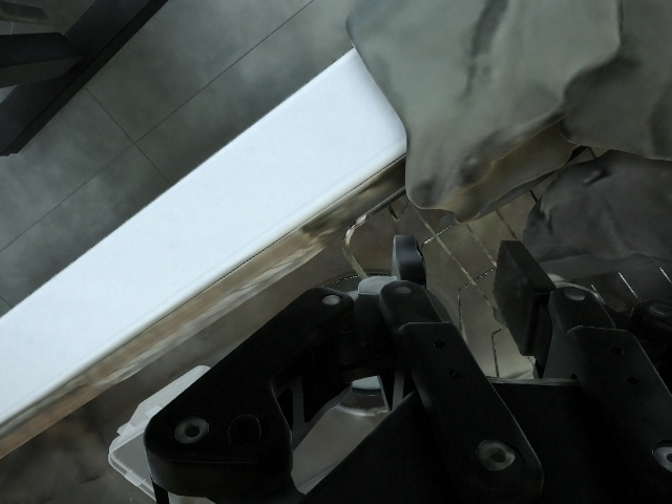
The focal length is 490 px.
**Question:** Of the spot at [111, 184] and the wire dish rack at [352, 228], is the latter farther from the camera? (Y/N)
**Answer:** N.

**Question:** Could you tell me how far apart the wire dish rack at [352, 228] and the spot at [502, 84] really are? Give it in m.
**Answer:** Roughly 0.109 meters in a straight line.

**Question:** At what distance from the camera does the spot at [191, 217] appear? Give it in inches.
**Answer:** 10.6 inches or so.

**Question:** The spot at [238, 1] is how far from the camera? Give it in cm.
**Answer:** I'd say 99.2 centimeters.

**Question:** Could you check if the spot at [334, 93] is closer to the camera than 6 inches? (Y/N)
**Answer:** N.

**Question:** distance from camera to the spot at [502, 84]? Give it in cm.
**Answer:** Its depth is about 22.1 centimeters.

